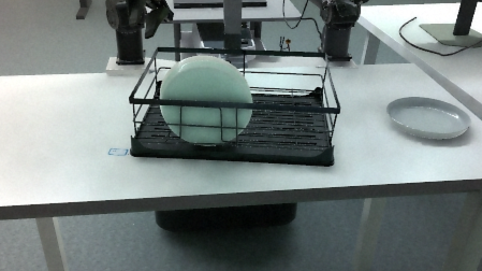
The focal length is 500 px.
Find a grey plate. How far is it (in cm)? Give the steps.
Position in the image: (449, 125)
Edges: (386, 111), (469, 124)
Apparent span = √((469 - 386)² + (124 - 111)²) = 84 px
Physical span ≈ 18.2 cm
Depth = focal length × physical span / apparent span = 500 × 18.2 / 84 = 108.3 cm
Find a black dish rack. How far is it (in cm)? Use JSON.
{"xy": [144, 100], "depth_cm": 94.2}
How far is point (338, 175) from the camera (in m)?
0.961
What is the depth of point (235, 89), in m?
0.938
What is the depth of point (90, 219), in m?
2.029
